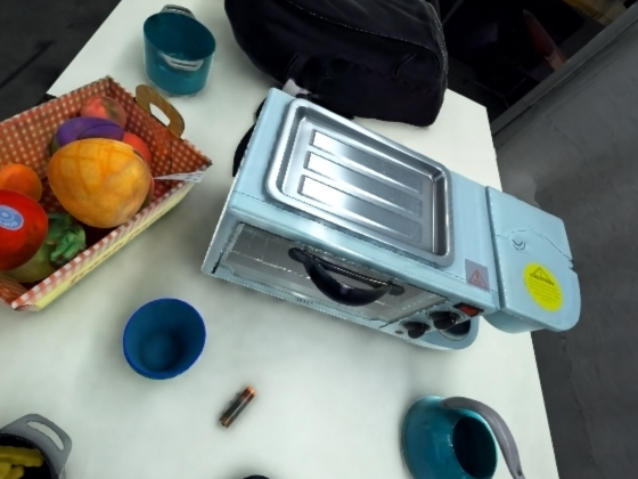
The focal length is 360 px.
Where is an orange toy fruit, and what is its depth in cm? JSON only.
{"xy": [114, 180], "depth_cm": 35.3}
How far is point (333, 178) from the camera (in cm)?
40.2
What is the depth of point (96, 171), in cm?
34.7
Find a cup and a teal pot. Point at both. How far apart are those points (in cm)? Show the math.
Cup: at (149, 338), depth ≈ 42.7 cm
Teal pot: at (168, 45), depth ≈ 65.3 cm
Difference in the image plane ≈ 46.4 cm
Depth difference = 65.3 − 42.7 = 22.6 cm
Total distance = √(difference in the image plane² + depth difference²) = √(46.4² + 22.6²) = 51.6 cm
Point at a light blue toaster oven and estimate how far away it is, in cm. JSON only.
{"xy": [536, 289], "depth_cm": 43.2}
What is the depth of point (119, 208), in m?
0.365
